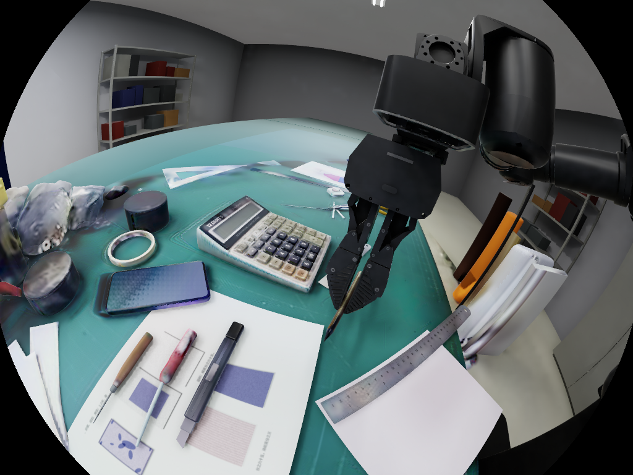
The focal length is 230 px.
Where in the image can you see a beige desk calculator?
[259, 251]

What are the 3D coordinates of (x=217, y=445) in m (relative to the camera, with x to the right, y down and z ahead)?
(-0.087, 0.183, 0.125)

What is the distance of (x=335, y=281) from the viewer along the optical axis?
0.792ft

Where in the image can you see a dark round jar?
[73,278]

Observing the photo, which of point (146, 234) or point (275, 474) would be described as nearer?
point (275, 474)

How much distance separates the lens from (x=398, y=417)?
17.8cm

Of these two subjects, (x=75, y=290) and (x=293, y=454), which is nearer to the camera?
(x=293, y=454)

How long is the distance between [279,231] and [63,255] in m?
0.388

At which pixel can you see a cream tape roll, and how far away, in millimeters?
(138,232), 321 millimeters

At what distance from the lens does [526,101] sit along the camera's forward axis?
0.100 m

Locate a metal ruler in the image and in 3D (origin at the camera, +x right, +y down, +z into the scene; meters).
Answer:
(358, 393), at (0.044, 0.166, 0.199)

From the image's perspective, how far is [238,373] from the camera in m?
0.195

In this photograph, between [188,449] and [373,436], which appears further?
[373,436]

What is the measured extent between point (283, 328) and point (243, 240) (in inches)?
6.38

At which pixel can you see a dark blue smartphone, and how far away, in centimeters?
[157,283], 24.9 centimeters

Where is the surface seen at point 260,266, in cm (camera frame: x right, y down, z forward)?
(-8.1, 4.2, 31.7)

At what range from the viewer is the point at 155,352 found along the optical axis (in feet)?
0.592

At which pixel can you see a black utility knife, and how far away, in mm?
(222, 356), 198 mm

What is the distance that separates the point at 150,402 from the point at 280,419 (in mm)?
130

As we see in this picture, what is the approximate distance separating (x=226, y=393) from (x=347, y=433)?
4.89 inches

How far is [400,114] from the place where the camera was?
75 millimetres

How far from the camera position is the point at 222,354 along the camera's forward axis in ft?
0.658

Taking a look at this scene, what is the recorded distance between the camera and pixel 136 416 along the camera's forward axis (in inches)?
4.55
